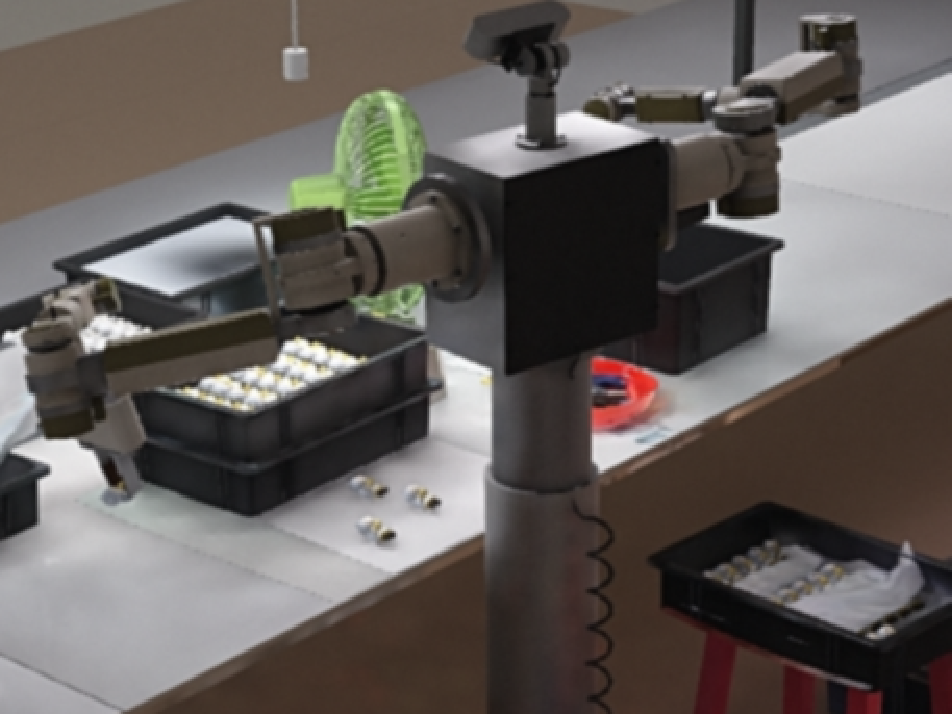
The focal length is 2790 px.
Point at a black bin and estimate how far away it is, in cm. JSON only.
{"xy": [369, 440], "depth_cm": 430.5}
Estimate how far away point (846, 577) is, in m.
4.425
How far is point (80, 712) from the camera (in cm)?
360.3
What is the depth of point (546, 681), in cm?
385.0
